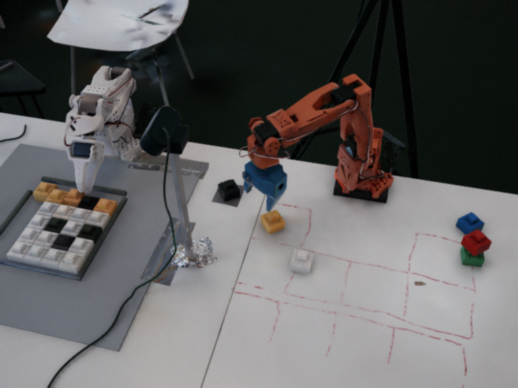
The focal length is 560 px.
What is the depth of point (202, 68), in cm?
273.9
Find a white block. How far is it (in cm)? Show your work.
Pixel: (302, 262)
Edge pixels: (299, 272), (304, 250)
Apparent size = sqrt((304 - 299)**2 + (272 - 250)**2) = 23 px
Real size ~ 3.7 cm
Depth = focal length * real size / apparent size = 560 * 3.7 / 23 = 90.1 cm
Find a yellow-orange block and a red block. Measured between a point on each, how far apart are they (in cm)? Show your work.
Yellow-orange block: at (276, 220), depth ~ 98.6 cm
Red block: at (473, 244), depth ~ 90.8 cm
Gap in the image plane ~ 31.9 cm
Depth gap = 98.6 - 90.8 = 7.8 cm
Distance = sqrt(gap in the image plane**2 + depth gap**2) = sqrt(31.9**2 + 7.8**2) = 32.8 cm
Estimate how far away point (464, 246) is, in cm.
92.9
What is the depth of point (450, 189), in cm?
106.9
